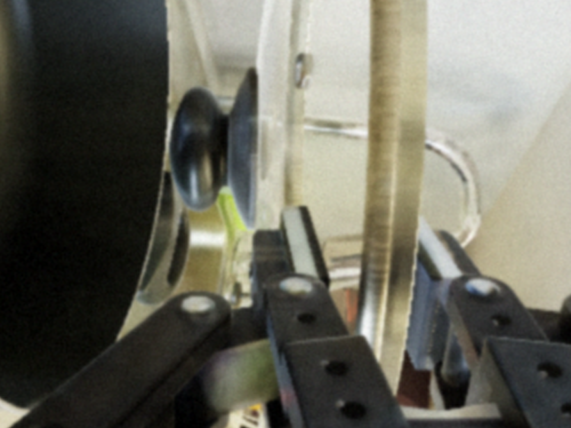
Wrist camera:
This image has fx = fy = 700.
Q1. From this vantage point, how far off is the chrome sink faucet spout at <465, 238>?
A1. 89.9 centimetres.

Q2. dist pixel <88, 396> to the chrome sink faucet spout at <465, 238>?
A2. 84.1 centimetres.

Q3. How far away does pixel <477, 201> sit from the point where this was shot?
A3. 90.4 centimetres.

